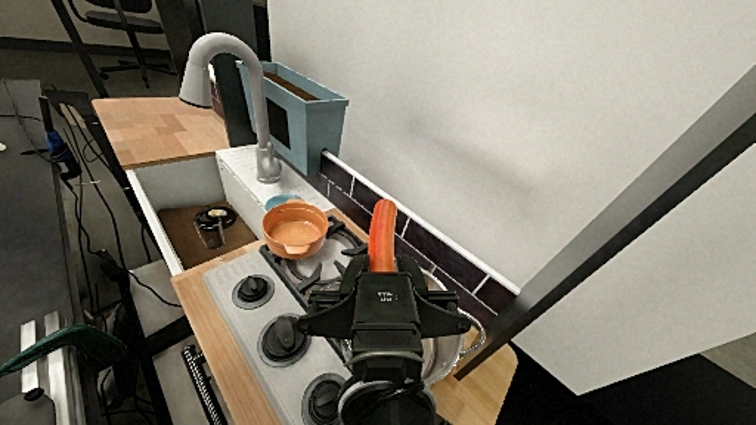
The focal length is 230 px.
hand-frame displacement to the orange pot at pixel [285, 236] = 14 centimetres to the left; 4 centimetres down; 15 centimetres forward
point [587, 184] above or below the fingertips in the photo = Above
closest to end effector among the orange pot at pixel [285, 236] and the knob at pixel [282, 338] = The knob
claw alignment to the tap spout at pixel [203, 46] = 24 centimetres to the left; 22 centimetres up
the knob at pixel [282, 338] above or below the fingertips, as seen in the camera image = Below
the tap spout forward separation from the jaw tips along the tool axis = 20 centimetres
